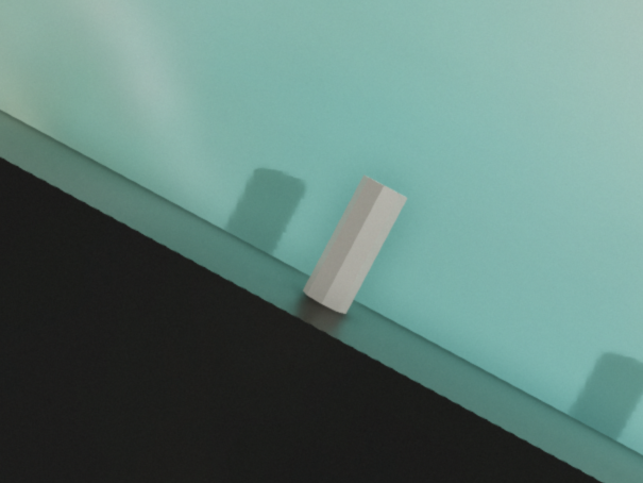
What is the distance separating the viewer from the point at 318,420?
0.454 feet

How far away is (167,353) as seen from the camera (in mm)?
140

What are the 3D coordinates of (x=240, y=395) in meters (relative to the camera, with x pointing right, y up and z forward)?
(-0.009, -0.017, 0.139)

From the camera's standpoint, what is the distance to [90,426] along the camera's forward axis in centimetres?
14.1

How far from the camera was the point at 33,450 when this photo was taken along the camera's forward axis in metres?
0.142

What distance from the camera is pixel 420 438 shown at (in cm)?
13.7

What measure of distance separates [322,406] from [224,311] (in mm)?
15

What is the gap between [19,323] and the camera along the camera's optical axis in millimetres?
141

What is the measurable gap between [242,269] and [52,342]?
25 millimetres

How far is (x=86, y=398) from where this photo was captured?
141 mm

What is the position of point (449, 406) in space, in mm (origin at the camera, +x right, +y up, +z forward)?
(14, -18, 137)

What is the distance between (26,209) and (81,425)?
2.5 cm

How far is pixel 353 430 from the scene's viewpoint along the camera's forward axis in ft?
0.452

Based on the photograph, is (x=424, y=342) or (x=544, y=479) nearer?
(x=544, y=479)

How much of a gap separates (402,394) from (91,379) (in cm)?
3.5

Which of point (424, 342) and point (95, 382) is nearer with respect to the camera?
point (95, 382)

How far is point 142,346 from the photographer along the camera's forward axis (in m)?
0.140

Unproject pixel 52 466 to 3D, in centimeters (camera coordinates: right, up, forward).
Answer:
(-3.0, -2.5, 14.2)
